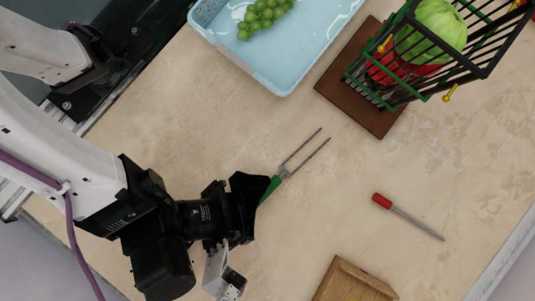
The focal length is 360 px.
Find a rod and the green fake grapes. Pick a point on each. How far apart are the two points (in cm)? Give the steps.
Rod: pixel (386, 205), depth ≈ 62.5 cm
Green fake grapes: pixel (270, 10), depth ≈ 61.5 cm
Gap in the image plane ≈ 39.5 cm
Depth gap = 62.5 - 61.5 = 1.0 cm
Distance = √(gap in the image plane² + depth gap²) = √(39.5² + 1.0²) = 39.5 cm
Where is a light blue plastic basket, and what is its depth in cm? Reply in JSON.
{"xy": [275, 66], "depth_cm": 65.2}
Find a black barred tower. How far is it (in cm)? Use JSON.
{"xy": [373, 118], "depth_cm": 64.3}
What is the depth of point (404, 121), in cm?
65.7
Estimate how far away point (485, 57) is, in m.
0.67
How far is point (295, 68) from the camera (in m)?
0.65
